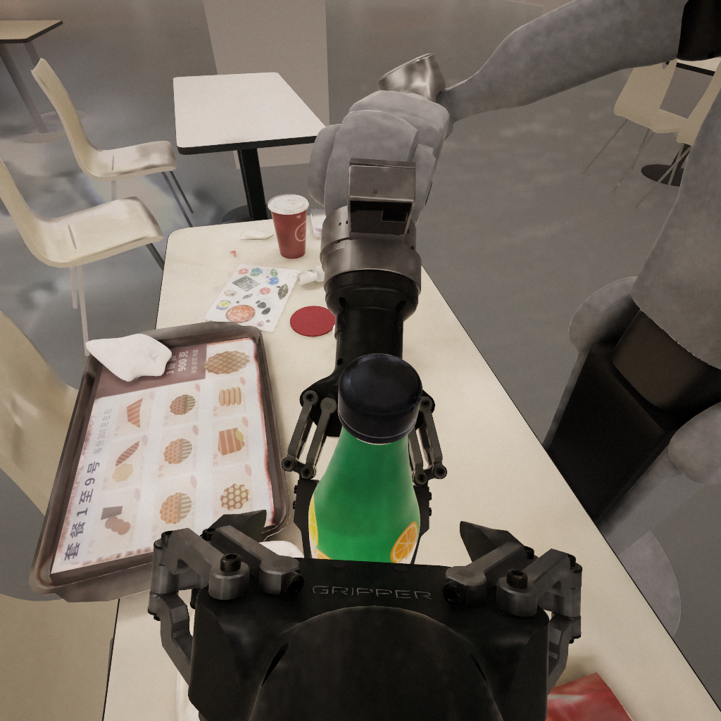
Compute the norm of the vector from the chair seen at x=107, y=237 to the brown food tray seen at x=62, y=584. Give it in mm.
1540 millimetres
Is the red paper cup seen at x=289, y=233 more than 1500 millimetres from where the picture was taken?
no
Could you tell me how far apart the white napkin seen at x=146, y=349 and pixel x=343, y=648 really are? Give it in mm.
702 millimetres
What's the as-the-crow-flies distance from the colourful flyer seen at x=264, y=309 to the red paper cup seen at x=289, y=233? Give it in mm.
204 millimetres
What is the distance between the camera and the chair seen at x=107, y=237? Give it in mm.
1602 millimetres
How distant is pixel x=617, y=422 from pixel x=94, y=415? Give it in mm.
779 millimetres
